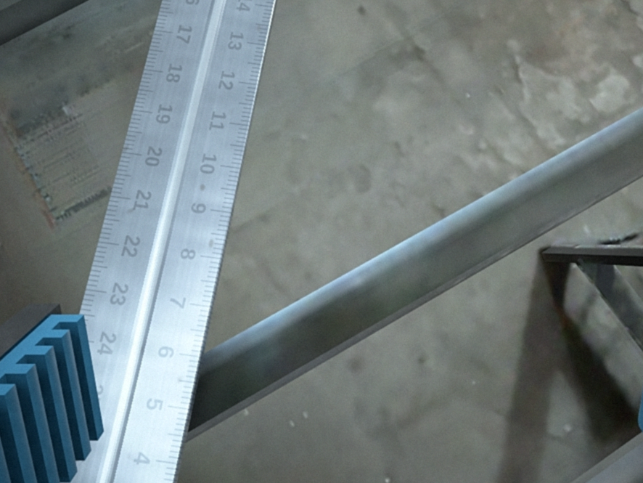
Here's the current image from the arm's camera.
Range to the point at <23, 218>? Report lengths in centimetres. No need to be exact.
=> 111cm
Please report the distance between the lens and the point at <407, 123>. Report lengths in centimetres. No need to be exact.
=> 114cm
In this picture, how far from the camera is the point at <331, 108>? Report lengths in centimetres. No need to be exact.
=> 115cm
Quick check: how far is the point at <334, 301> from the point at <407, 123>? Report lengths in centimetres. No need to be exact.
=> 103cm
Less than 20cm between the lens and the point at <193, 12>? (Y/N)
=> Y
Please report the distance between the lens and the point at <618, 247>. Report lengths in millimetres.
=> 860mm
